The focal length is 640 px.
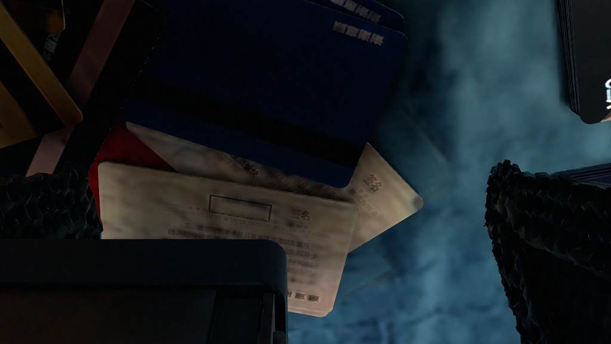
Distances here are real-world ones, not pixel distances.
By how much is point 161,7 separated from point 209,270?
126 mm

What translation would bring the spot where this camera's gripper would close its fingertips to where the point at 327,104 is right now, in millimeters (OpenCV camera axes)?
(9, -25, 33)

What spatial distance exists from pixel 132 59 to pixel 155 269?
5.12 inches

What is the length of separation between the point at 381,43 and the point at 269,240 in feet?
0.373

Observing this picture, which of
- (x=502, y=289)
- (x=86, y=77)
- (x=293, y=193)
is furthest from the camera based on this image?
(x=502, y=289)

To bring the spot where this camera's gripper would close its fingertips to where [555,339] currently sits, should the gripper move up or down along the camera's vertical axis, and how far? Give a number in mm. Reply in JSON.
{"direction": "down", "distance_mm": 24}

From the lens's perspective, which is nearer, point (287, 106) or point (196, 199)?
point (287, 106)

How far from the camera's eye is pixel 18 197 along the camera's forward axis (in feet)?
0.361

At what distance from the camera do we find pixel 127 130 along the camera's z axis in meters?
0.202

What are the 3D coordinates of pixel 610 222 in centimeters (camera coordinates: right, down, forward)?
(4.5, 0.8, 9.6)

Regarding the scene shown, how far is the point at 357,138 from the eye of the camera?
18.9 centimetres

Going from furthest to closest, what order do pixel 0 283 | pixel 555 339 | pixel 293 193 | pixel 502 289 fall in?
pixel 502 289 → pixel 293 193 → pixel 555 339 → pixel 0 283

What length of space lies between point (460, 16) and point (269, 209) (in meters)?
0.085

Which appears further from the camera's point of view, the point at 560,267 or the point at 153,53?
the point at 153,53

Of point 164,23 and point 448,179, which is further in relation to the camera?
point 448,179

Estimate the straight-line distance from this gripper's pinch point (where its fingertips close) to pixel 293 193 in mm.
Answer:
57

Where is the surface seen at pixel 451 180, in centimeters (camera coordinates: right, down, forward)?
(4.8, 0.3, 21.1)

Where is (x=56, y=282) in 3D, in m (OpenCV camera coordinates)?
(-0.023, 0.010, 0.061)

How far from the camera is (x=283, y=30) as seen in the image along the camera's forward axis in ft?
0.565

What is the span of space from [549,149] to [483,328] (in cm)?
8.4

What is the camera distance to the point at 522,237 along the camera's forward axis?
128 millimetres

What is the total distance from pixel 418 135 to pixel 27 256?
15.3 cm

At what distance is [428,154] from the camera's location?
0.206m

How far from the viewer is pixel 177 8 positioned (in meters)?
0.172

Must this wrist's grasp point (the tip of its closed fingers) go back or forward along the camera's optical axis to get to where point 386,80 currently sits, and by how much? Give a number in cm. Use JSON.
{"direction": "forward", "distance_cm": 2.6}

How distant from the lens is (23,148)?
20.5 centimetres

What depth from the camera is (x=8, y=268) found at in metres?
0.063
